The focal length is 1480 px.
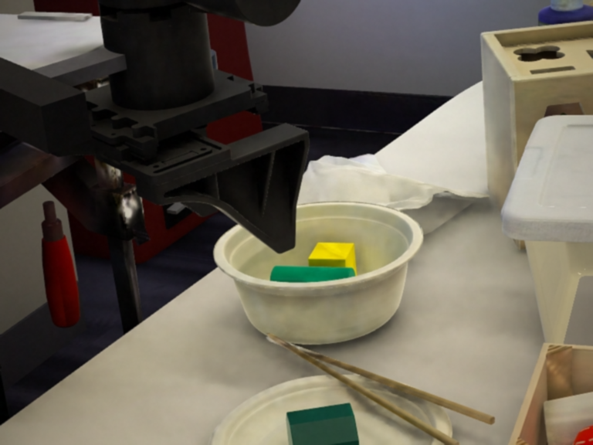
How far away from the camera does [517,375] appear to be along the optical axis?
1004 millimetres

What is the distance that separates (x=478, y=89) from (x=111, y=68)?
0.846 metres

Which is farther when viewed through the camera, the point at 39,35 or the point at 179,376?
the point at 39,35

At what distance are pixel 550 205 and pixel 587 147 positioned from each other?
109 millimetres

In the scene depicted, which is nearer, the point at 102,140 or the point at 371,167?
the point at 102,140

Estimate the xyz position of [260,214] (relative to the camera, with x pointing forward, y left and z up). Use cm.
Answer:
(82.9, 2.0, 0.5)

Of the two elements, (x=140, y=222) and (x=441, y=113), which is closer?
(x=140, y=222)

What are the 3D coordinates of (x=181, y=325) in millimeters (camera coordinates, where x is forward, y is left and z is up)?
(1121, 87, -78)

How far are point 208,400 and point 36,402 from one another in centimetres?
12.2

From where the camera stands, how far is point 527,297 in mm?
1109

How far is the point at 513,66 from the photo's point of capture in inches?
45.85

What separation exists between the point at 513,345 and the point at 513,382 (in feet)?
0.173

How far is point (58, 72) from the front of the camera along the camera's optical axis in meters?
0.766

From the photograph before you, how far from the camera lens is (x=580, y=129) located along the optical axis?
1089 millimetres

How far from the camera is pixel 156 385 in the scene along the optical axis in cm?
103.8

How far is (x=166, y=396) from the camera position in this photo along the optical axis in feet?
3.353

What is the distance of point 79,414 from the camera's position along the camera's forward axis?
39.79 inches
